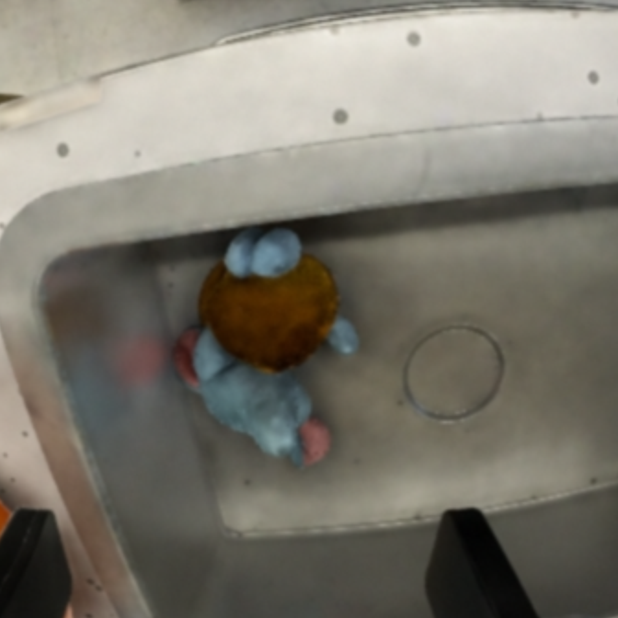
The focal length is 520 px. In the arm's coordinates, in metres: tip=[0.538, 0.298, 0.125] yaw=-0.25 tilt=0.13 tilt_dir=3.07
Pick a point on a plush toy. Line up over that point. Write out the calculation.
Plush toy: at (251, 339)
Where the gripper would land: (278, 366)
Offset right in the image ≈ -0.008 m
Offset up in the image ≈ 0.010 m
Image right, in the arm's axes = (cos(yaw), sin(yaw)) = (cos(-0.25), sin(-0.25)) = (0.969, -0.247)
Image up, in the arm's axes = (-sin(yaw), cos(yaw)) = (0.247, 0.969)
Move = offset right × image right + offset up × image up = -0.008 × (0.969, -0.247) + 0.010 × (0.247, 0.969) = (-0.005, 0.012) m
New position = tip + move = (0.538, 0.298) + (-0.005, 0.012) = (0.533, 0.310) m
Distance to move = √((-0.005)² + 0.012²) = 0.013 m
Lined up before moving (within 0.02 m)? 0.013 < 0.02, so yes
